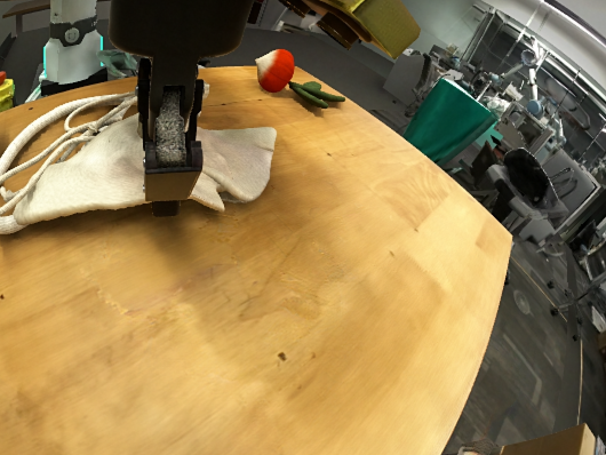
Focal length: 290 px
Query: Do you think the plush radish toy located at <280, 65> or the thick white rope located at <6, 228> is closer to the camera?
Result: thick white rope
Query: How much distance separates the camera from pixel <405, 152> in cm?
Result: 46.9
Query: Of pixel <121, 320> and pixel <157, 423>, which one is farther from the camera?
Result: pixel <121, 320>
Query: What's the depth of pixel <252, 181> in this frame in cm?
Result: 27.1
Query: Camera distance of pixel <406, 454> in cm?
Result: 15.1
Query: How far does the camera sit from pixel <294, 448> in cm?
Result: 14.0
Query: Can you tell how far pixel <85, 356> is from the camera in cm?
Result: 13.0
Query: what's the real distance the plush radish toy located at <280, 65> to the thick white rope located at <6, 228>
[cm]
Result: 41.6
